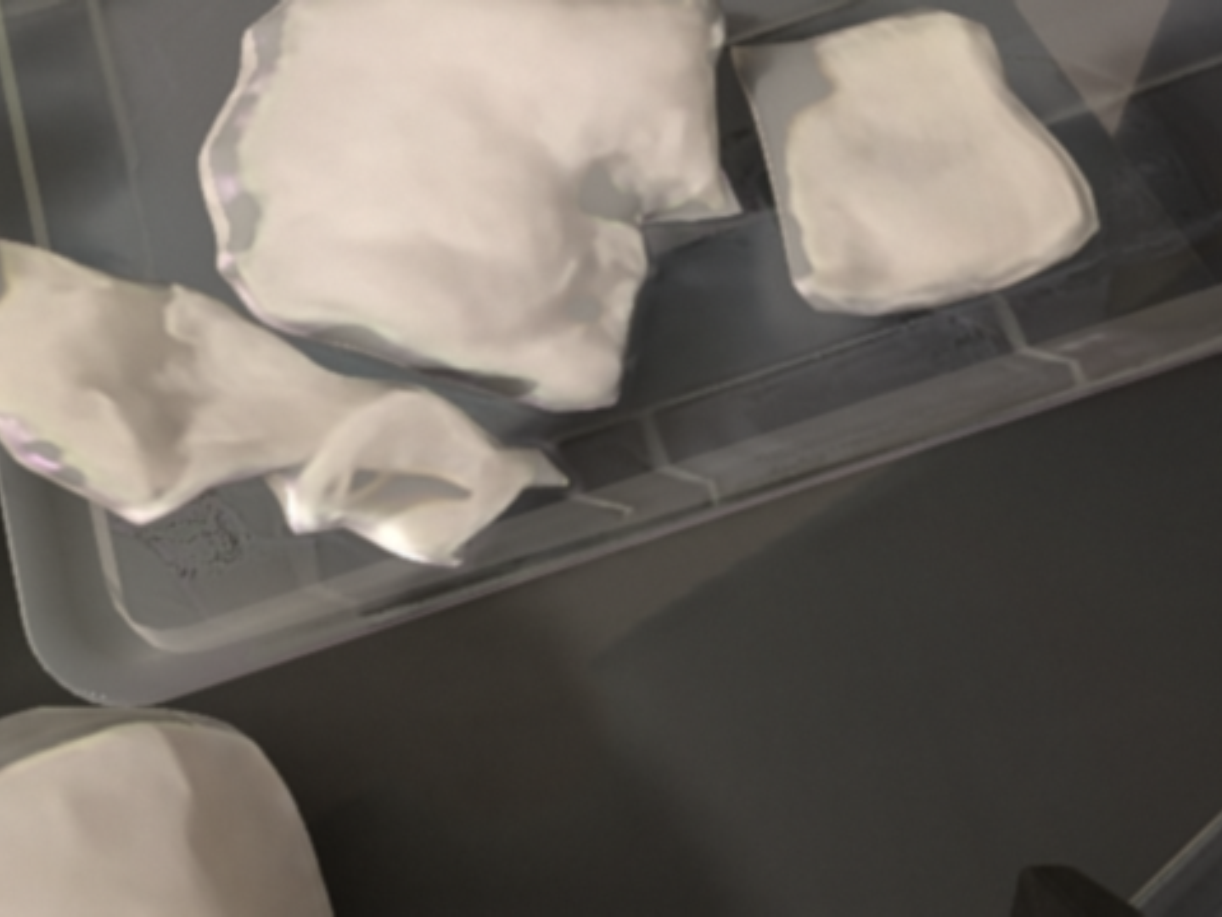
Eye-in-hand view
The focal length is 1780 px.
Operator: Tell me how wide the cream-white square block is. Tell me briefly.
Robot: The real width of the cream-white square block is roughly 5.6 centimeters.
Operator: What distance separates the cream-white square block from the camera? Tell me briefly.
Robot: The estimated depth of the cream-white square block from the camera is 36.9 centimeters.
